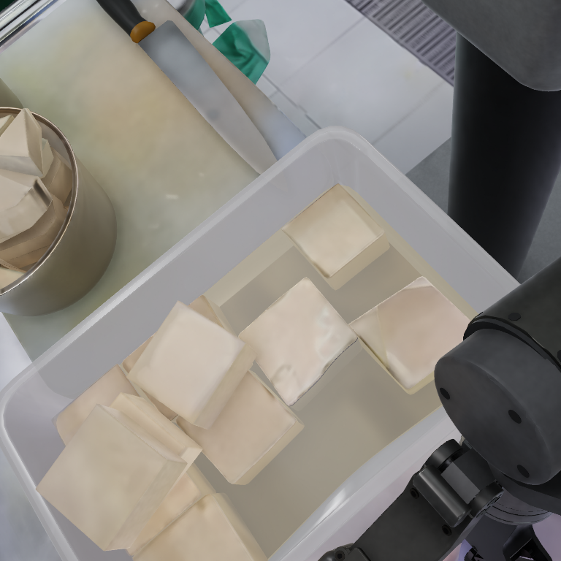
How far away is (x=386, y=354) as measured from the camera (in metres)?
0.523

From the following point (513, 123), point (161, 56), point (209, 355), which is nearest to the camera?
point (209, 355)

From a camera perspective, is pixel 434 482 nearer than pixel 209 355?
Yes

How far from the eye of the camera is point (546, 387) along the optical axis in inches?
8.80

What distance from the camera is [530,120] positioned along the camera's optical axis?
608 millimetres

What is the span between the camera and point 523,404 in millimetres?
221

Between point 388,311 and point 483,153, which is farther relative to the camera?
point 483,153

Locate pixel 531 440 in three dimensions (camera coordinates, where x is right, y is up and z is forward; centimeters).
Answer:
(8.6, -5.5, 22.5)

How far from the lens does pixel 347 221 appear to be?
56.6 cm

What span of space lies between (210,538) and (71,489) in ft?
0.384

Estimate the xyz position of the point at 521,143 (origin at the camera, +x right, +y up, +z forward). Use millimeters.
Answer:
(237, 135, 649)

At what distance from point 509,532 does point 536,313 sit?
6.90 inches

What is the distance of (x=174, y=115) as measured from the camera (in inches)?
26.53

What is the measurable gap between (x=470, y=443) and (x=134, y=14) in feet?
1.988

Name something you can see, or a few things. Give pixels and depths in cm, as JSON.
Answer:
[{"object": "clear plastic tub", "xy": [352, 405], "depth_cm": 52.1}, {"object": "cream tofu block", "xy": [136, 464], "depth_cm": 45.5}, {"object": "large steel bowl", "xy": [88, 223], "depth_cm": 56.9}, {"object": "long knife", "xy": [157, 44], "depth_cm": 69.4}]

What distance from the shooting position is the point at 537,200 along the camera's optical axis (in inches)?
31.19

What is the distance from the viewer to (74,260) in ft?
1.854

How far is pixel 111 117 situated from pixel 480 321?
54.0cm
